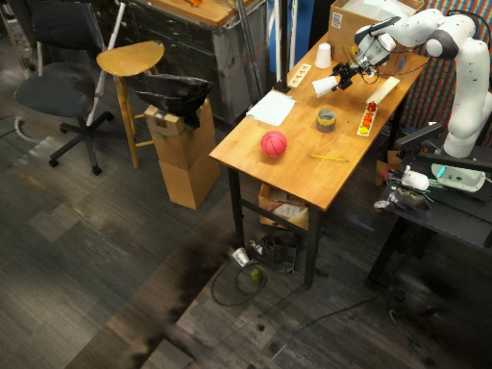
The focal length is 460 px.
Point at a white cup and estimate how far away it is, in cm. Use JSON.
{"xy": [325, 85], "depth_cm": 218.5}
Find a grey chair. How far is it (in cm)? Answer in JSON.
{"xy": [43, 93], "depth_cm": 296.2}
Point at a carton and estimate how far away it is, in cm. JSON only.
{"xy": [179, 179], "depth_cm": 278.1}
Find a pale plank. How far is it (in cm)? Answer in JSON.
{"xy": [385, 90], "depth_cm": 226.0}
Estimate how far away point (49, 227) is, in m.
2.960
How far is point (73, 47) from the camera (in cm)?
290.3
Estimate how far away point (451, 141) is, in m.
1.886
